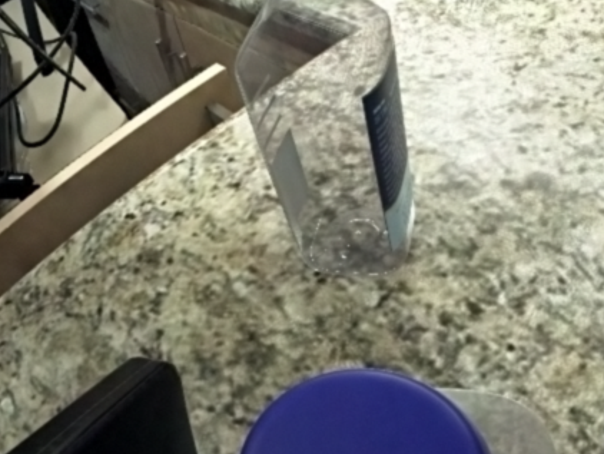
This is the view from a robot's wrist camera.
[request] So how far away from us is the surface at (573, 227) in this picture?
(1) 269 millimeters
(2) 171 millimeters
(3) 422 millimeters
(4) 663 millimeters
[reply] 1
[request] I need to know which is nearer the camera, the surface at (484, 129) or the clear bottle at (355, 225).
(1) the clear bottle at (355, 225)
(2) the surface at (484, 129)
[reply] 1
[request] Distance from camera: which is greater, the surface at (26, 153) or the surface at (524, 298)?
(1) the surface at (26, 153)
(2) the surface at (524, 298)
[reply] 1
